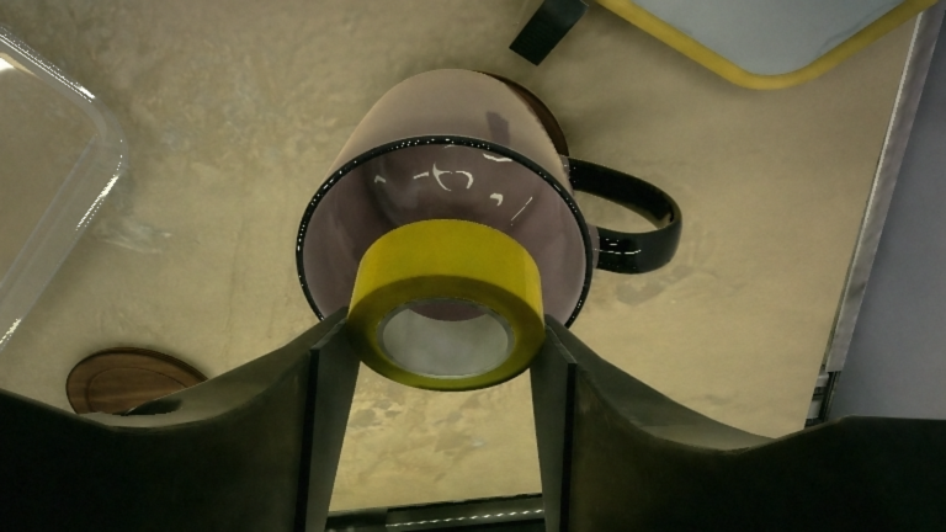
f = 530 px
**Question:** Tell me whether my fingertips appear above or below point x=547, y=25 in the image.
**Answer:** below

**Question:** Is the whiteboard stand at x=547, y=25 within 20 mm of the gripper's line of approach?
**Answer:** no

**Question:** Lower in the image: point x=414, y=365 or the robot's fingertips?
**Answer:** point x=414, y=365

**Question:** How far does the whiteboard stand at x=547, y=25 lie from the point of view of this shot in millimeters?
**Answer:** 178

